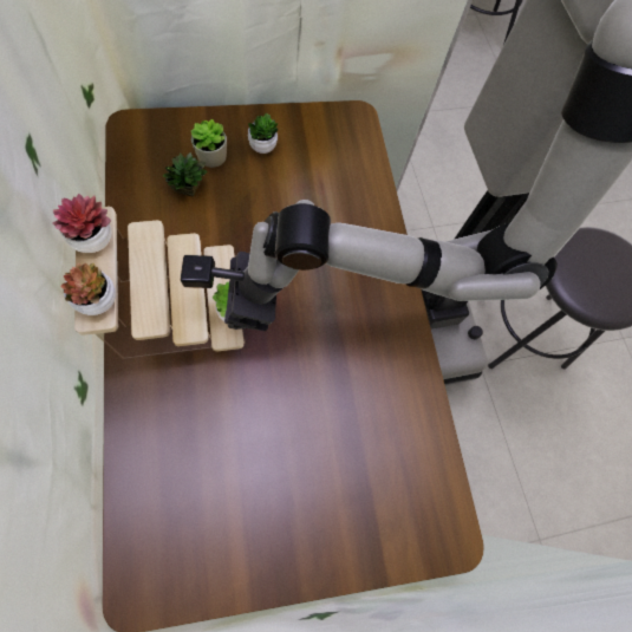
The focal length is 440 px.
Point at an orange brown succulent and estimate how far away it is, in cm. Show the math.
Pixel: (80, 291)
Edges: (70, 305), (105, 274)
Size in the image = √((105 − 70)² + (305 − 274)²) = 47 px
True size ≈ 5.9 cm
Distance from the camera = focal length × true size / size in the image = 440 × 5.9 / 47 = 55.2 cm
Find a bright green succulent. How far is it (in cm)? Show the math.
Pixel: (207, 148)
Edges: (194, 148), (226, 138)
Size in the image = √((226 − 194)² + (148 − 138)²) = 34 px
True size ≈ 7.0 cm
Distance from the camera = focal length × true size / size in the image = 440 × 7.0 / 34 = 90.6 cm
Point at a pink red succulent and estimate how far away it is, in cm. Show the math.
Pixel: (84, 222)
Edges: (63, 239), (101, 207)
Size in the image = √((101 − 63)² + (239 − 207)²) = 50 px
True size ≈ 6.6 cm
Distance from the camera = focal length × true size / size in the image = 440 × 6.6 / 50 = 58.1 cm
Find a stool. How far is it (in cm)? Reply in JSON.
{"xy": [591, 292], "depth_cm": 123.0}
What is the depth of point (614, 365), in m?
1.677
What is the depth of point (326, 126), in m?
0.998
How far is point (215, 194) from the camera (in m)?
0.914
